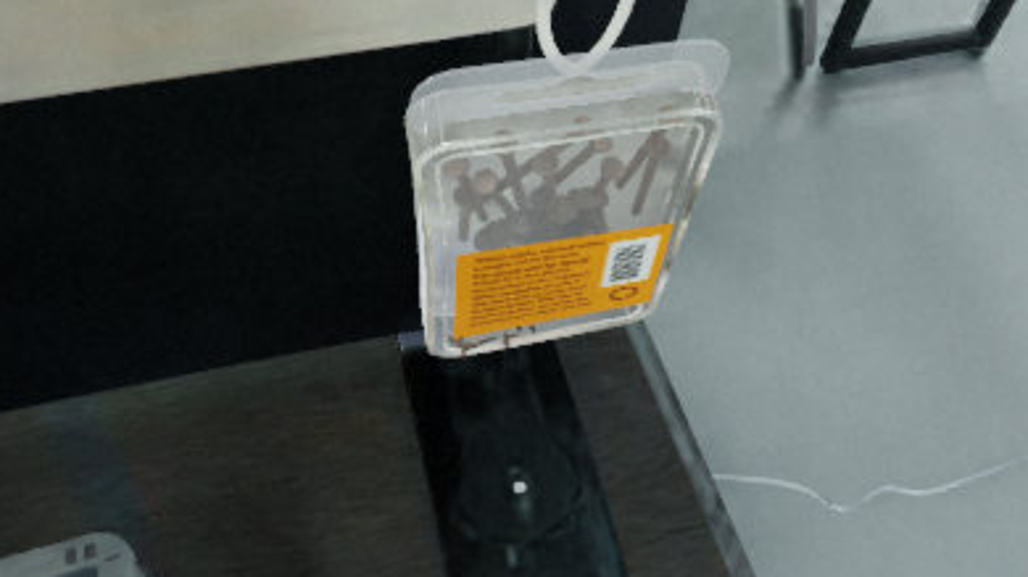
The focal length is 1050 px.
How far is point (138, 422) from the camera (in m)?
0.49
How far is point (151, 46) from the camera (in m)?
0.28
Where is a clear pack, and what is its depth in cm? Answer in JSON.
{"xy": [575, 201], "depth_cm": 22.6}
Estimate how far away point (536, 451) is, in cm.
51.0
